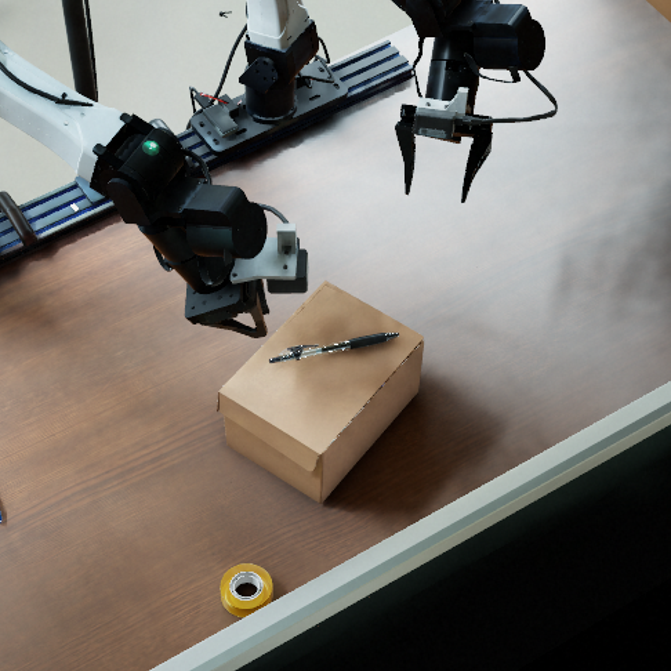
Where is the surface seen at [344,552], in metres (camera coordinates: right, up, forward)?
(0.010, -0.233, 2.041)

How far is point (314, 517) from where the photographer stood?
2.068m

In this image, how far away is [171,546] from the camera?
2.042m

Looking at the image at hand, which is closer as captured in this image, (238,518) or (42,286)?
(238,518)

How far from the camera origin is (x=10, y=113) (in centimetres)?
185.6

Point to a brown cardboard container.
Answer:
[305, 421]

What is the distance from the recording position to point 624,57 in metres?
2.514

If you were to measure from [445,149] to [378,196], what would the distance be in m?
0.117

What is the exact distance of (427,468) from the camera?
210.9 centimetres

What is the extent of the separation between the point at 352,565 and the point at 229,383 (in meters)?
0.478

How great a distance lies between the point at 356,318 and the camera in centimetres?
210.8

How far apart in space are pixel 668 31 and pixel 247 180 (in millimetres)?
621

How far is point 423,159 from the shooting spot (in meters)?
2.395

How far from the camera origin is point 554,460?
1.682m

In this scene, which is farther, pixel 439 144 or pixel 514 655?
pixel 439 144

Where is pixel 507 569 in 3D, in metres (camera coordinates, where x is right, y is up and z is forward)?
(0.146, -0.199, 1.618)

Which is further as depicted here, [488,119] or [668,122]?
[668,122]

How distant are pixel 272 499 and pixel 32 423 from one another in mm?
289

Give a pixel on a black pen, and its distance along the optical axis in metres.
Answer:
(341, 345), 2.072 metres
